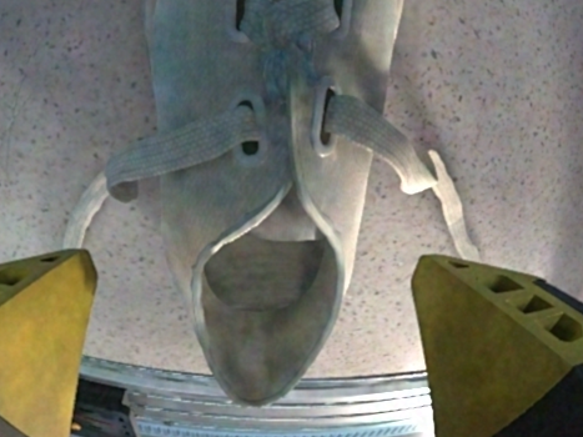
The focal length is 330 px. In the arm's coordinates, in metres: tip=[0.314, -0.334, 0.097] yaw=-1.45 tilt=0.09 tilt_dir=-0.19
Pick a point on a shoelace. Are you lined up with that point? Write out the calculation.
Shoelace: pixel (402, 156)
Spot straight below the gripper: (250, 195)
Error right in the image ≈ 0.045 m
Error up in the image ≈ 0.033 m
Image right, in the arm's axes = (cos(yaw), sin(yaw)) = (cos(-1.45), sin(-1.45)) = (0.121, -0.993)
Image up, in the arm's axes = (-sin(yaw), cos(yaw)) = (0.993, 0.121)
Move = error right × image right + error up × image up = 0.045 × (0.121, -0.993) + 0.033 × (0.993, 0.121) = (0.038, -0.041) m
New position = tip + move = (0.314, -0.334) + (0.038, -0.041) = (0.352, -0.375) m
Length of the move = √(0.038² + (-0.041)²) = 0.056 m
Lined up (within 0.02 m)? 0.056 ≥ 0.02, so no
